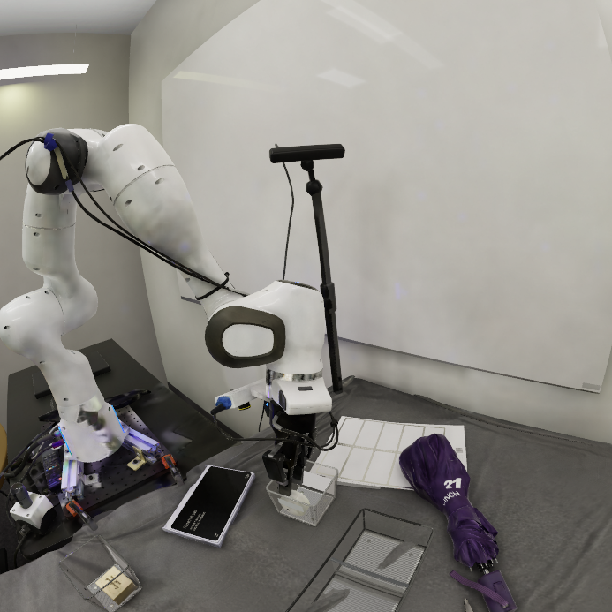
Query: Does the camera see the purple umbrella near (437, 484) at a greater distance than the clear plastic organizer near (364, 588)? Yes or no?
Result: yes
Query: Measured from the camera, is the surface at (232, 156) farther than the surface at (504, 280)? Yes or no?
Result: yes
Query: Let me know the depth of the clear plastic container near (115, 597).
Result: 32.6 cm
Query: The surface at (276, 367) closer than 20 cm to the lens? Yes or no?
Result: no
